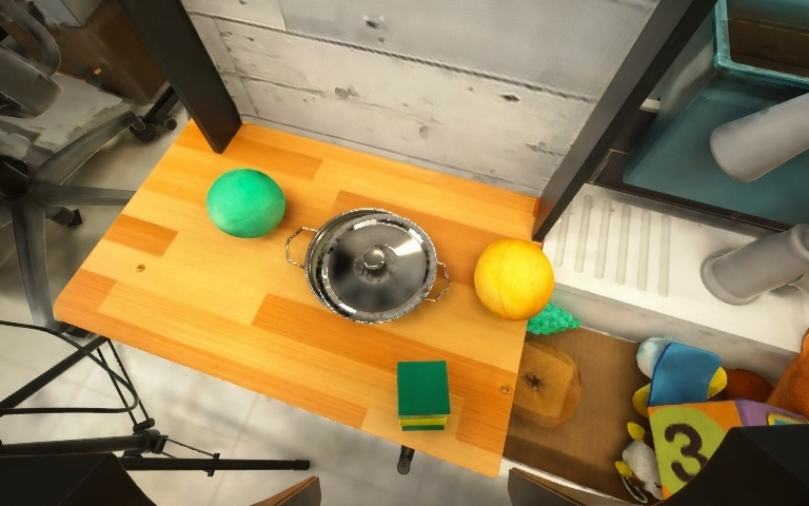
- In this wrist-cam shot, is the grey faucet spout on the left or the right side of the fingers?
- Right
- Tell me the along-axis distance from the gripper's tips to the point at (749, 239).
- 21.0 centimetres
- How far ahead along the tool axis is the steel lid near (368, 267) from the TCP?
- 15.7 centimetres
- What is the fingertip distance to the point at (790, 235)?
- 31.0 centimetres
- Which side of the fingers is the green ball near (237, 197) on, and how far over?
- Left by 13.4 centimetres
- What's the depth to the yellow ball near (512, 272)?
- 26.6 centimetres
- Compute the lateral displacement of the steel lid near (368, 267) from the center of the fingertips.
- Left by 2.9 centimetres
